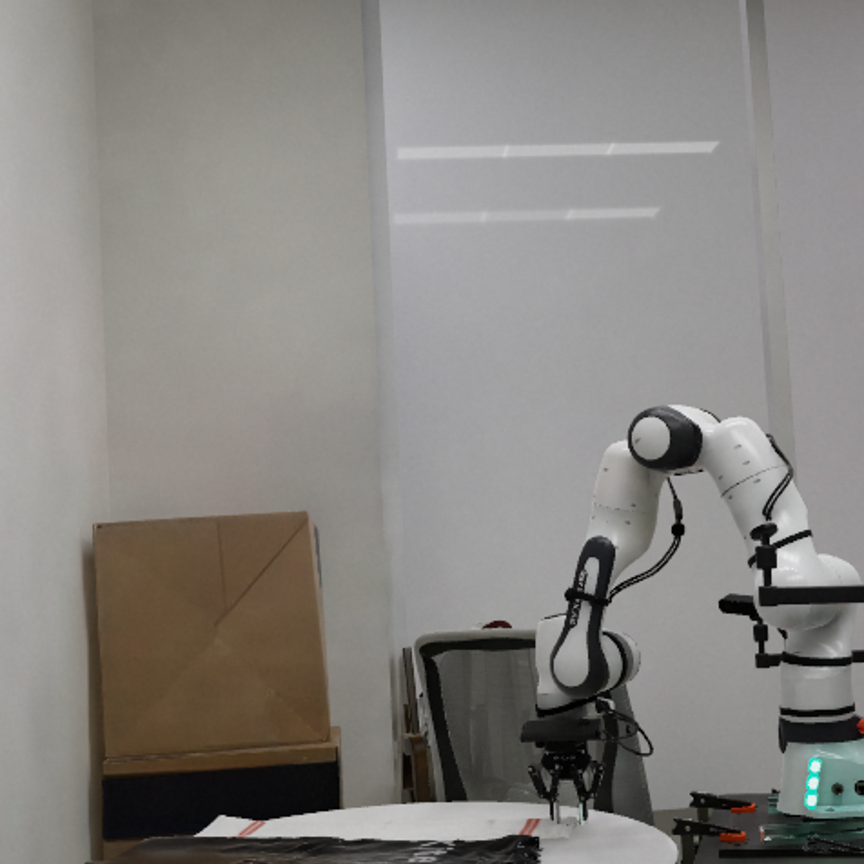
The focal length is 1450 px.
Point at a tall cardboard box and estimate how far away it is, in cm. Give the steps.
Position in the image: (186, 603)
Opposite edges: (205, 517), (218, 751)
Size in pixels = √((218 − 205)² + (751 − 517)²) = 234 px
Physical size ≈ 54.6 cm
Distance = focal length × physical size / size in pixels = 1450 × 54.6 / 234 = 338.3 cm
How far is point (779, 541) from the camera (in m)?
2.194
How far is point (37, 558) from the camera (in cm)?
294.5
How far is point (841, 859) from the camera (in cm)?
207.7
